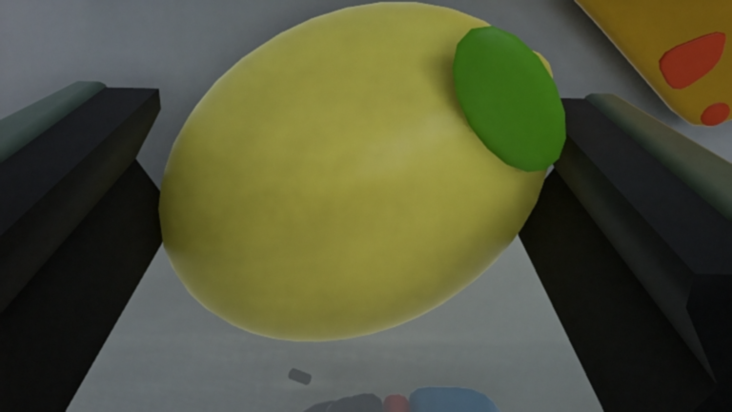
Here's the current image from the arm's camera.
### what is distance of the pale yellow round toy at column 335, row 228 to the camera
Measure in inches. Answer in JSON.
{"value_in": 2.9}

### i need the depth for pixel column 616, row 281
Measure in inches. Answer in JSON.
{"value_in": 2.8}

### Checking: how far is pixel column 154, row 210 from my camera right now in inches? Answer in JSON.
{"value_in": 3.7}

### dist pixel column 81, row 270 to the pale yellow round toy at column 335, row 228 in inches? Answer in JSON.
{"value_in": 1.1}

